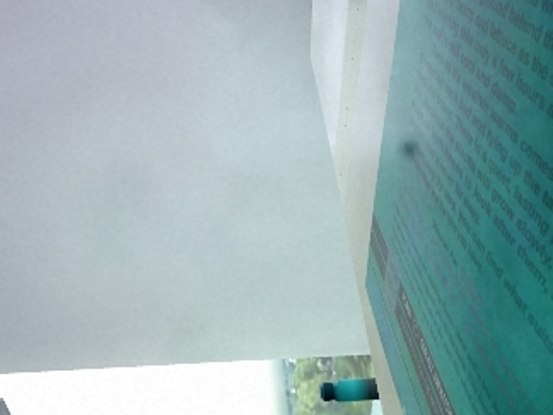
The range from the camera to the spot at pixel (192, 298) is 167.7 cm.
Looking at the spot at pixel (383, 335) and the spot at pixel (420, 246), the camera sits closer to the spot at pixel (420, 246).
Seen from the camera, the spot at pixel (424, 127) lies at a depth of 19.4 cm.
